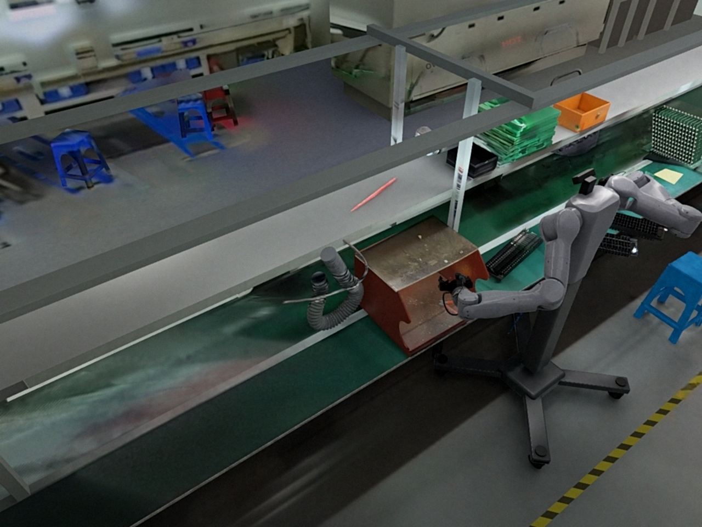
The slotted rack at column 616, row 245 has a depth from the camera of 2.74m.
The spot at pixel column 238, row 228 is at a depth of 1.37m.
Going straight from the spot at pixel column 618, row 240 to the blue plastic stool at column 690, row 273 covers 0.62m.
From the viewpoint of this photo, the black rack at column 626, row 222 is 2.87m away.
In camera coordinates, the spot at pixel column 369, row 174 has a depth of 1.55m.
